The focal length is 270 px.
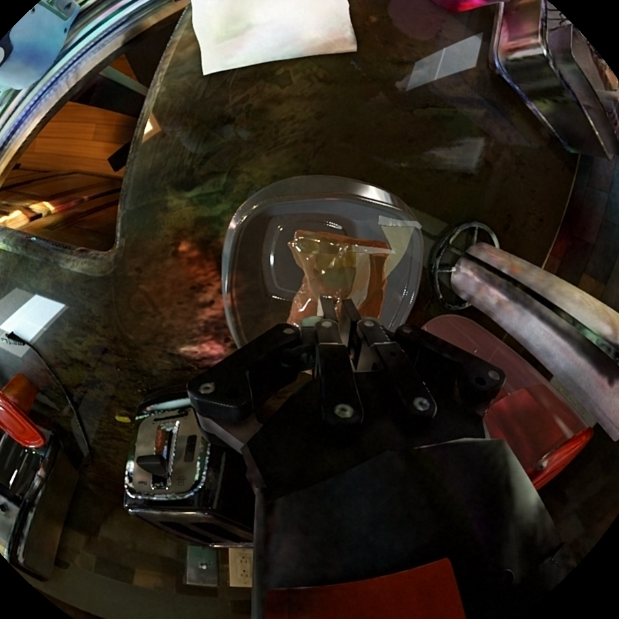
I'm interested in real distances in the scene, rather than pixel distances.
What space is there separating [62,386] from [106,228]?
0.975 ft

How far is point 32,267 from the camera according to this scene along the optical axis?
8.44 inches

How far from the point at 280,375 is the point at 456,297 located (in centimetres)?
32.2

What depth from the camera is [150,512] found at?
0.642ft

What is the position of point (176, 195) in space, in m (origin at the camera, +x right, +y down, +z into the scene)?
(-0.130, -0.111, 0.225)

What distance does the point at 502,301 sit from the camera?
0.232 meters

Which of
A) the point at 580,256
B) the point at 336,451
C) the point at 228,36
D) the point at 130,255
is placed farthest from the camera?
the point at 580,256

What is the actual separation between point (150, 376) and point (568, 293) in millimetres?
500

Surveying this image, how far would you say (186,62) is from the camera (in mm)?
157

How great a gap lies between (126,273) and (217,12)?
0.301m

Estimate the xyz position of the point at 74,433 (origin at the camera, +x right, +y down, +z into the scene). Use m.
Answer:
(-0.504, 0.281, 0.380)

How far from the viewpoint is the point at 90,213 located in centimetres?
42.0

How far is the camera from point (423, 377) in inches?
4.98

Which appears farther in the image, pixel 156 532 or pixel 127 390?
pixel 156 532

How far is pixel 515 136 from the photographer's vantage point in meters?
0.239

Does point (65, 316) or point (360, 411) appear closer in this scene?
point (360, 411)

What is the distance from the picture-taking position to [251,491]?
0.275 meters
